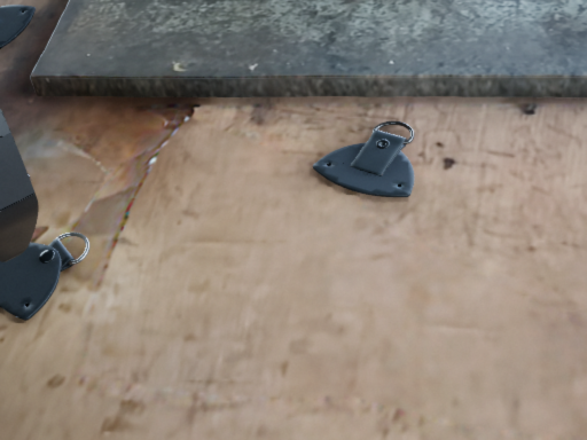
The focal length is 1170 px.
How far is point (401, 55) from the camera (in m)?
0.62
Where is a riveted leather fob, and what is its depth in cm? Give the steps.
Location: (373, 178)
Endpoints: (322, 157), (409, 159)
Size in the image = √((409 - 322)² + (159 - 157)²) = 87 px
Actual size ≈ 4.3 cm
Distance = focal length · actual size / size in the image = 1170 · 4.3 / 87 = 57.8 cm
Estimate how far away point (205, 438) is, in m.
0.47
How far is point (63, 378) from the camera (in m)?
0.50
